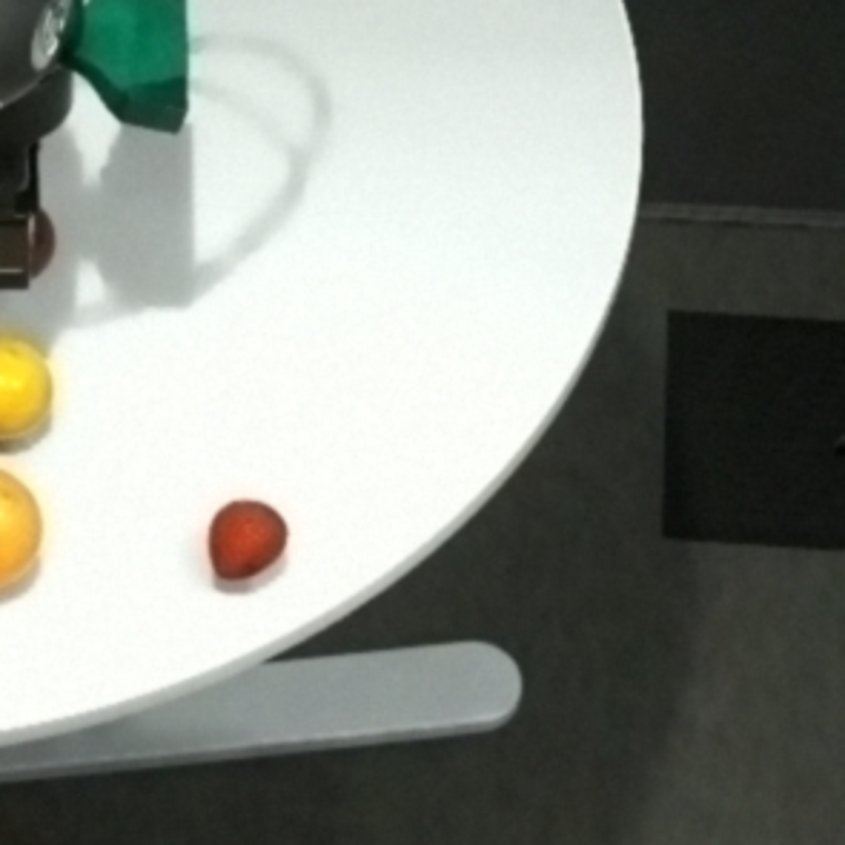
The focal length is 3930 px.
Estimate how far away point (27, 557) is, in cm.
222.4
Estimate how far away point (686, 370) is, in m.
3.277
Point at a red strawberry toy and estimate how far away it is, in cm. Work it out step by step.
Position in the image: (250, 542)
Opposite edges: (209, 547), (286, 528)
Span in the image = sqrt((286 - 209)**2 + (547 - 528)**2) = 79 px
Physical span ~ 4.4 cm
Depth = focal length * physical span / span in the image = 3930 * 4.4 / 79 = 218.9 cm
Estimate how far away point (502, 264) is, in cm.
237.4
